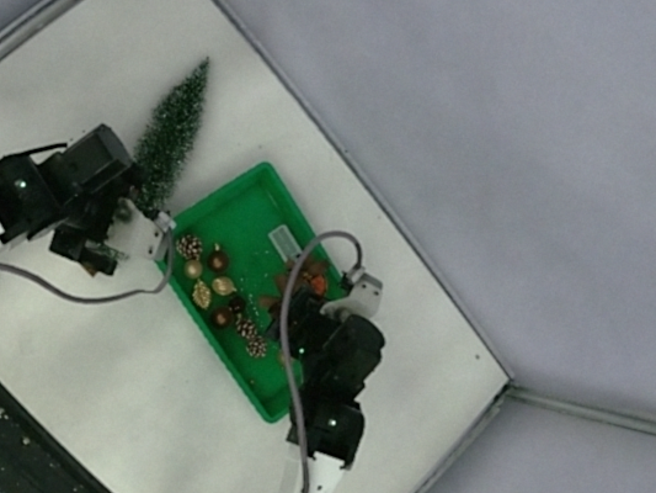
Input: Now find how far the surface at column 161, row 48 is from the surface at column 318, row 418. Give it in millimeters. Leave out the unit.
Output: 689
Input: Determine whether the surface at column 161, row 48 is located at a distance greater than 2000 millimetres from the camera.
Output: no
Input: I wonder if the surface at column 524, row 324 is further away from the camera than the surface at column 318, row 418.
Output: yes
